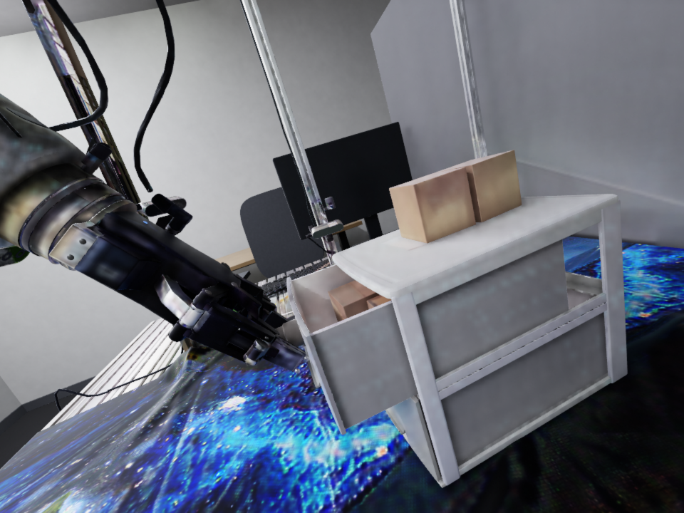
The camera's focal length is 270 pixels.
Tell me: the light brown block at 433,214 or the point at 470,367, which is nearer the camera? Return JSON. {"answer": "point at 470,367"}
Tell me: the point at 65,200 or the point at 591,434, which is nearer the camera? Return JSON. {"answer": "point at 65,200"}
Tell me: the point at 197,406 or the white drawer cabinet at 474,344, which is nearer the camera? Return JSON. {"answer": "white drawer cabinet at 474,344"}
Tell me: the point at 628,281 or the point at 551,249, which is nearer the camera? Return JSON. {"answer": "point at 551,249"}
